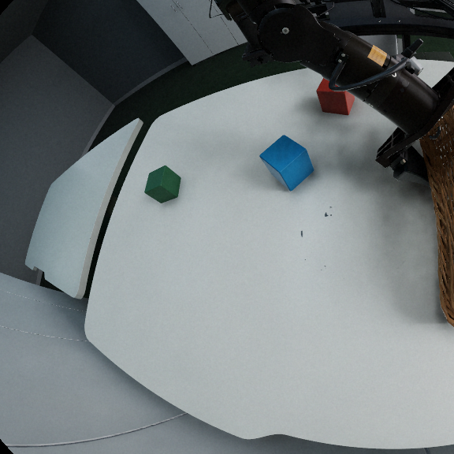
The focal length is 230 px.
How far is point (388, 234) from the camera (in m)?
0.235
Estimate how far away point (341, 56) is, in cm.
13.6
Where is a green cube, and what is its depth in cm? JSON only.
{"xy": [163, 187], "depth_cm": 39.3}
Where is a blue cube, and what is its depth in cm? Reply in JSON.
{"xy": [295, 166], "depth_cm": 28.4}
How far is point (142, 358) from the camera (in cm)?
32.4
